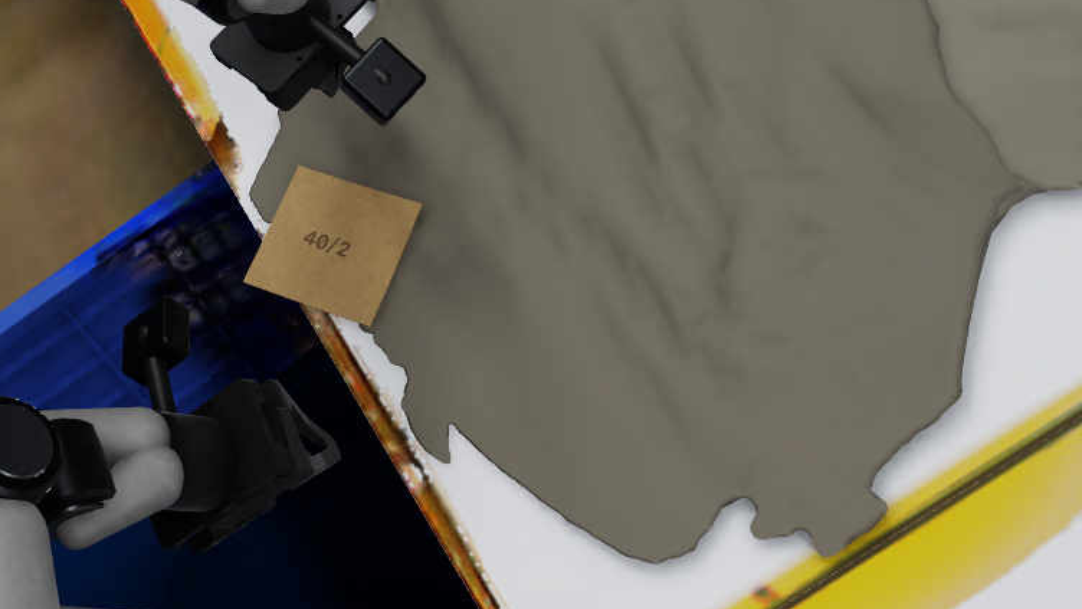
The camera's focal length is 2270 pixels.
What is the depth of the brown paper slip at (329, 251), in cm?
164.6
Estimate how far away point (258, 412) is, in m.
1.369
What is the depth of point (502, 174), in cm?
157.8
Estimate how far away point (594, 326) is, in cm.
150.2
